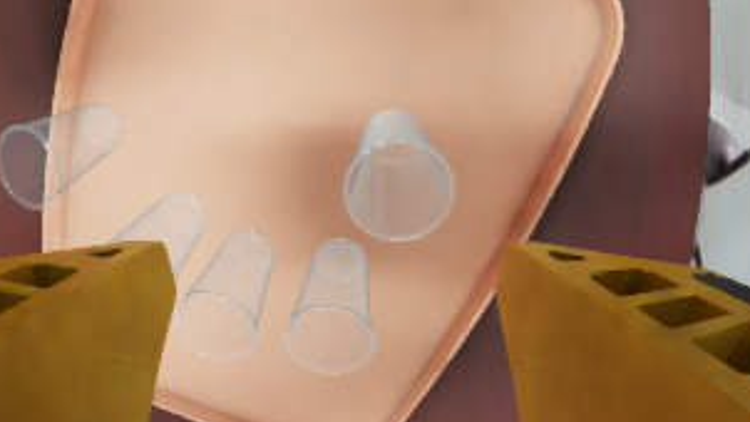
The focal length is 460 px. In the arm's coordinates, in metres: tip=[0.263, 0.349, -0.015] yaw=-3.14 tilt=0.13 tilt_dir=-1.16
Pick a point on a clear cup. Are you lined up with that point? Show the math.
Clear cup: pixel (391, 147)
Going straight down, the gripper lands at: (346, 177)
Error right in the picture ≈ 0.014 m
Error up in the picture ≈ -0.008 m (as if seen from straight overhead; perspective puts the point's pixel above the landing spot)
Picture right, in the arm's axes = (cos(yaw), sin(yaw)) = (cos(-3.14), sin(-3.14)) = (-1.000, -0.002)
Picture up, in the arm's axes = (-sin(yaw), cos(yaw)) = (0.002, -1.000)
Move = error right × picture right + error up × picture up = 0.014 × (-1.000, -0.002) + (-0.008) × (0.002, -1.000) = (-0.014, 0.008) m
Goal = tip + move = (0.263, 0.349) + (-0.014, 0.008) = (0.249, 0.357) m
Length of the move = √((-0.014)² + 0.008²) = 0.016 m
Lined up (within 0.02 m)? 0.016 < 0.02, so yes
